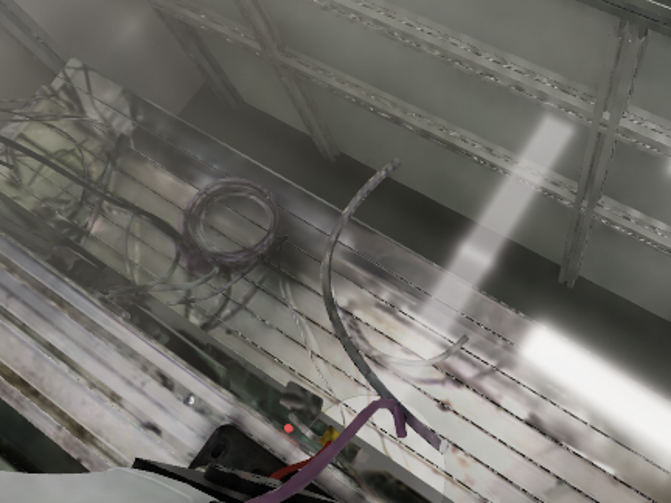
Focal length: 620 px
The surface at column 76, row 354 closer than 300 mm to the lens? (yes/no)
Answer: no
The cable at column 340, row 328 closer than 300 mm to the lens? (yes/no)
Answer: no
The surface at column 10, row 337 closer than 800 mm to the lens? (yes/no)
Answer: yes
The surface at column 69, row 450 closer than 200 mm to the lens? (yes/no)
Answer: no
The surface at column 399, row 421 closer than 270 mm to the lens? (yes/no)
Answer: no
